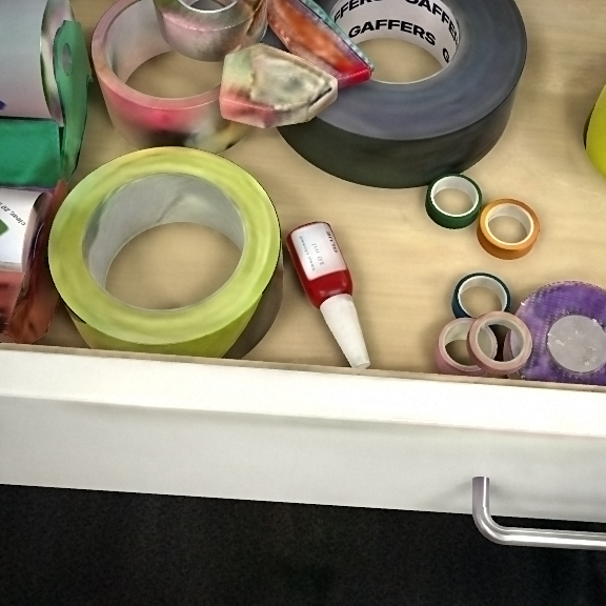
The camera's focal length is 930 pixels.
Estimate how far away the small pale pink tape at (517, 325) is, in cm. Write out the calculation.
Physical size ≈ 3.4 cm
Opposite edges: (466, 342), (532, 342)
Size in pixels = 532 - 466 = 66 px
Depth = focal length × physical size / size in pixels = 930 × 3.4 / 66 = 47.9 cm
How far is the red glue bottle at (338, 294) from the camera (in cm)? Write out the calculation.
Physical size ≈ 2.4 cm
Opposite edges: (312, 305), (353, 288)
Size in pixels = √((353 - 312)² + (305 - 288)²) = 44 px
Depth = focal length × physical size / size in pixels = 930 × 2.4 / 44 = 50.7 cm
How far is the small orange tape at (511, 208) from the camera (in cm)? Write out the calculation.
Physical size ≈ 3.4 cm
Opposite edges: (478, 219), (536, 238)
Size in pixels = √((536 - 478)² + (238 - 219)²) = 61 px
Depth = focal length × physical size / size in pixels = 930 × 3.4 / 61 = 51.8 cm
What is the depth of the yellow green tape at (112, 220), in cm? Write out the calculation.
Physical size ≈ 11.6 cm
Opposite edges: (47, 241), (282, 258)
Size in pixels = √((282 - 47)² + (258 - 241)²) = 236 px
Depth = focal length × physical size / size in pixels = 930 × 11.6 / 236 = 45.7 cm
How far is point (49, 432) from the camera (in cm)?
40.5
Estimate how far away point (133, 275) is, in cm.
50.7
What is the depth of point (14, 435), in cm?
41.0
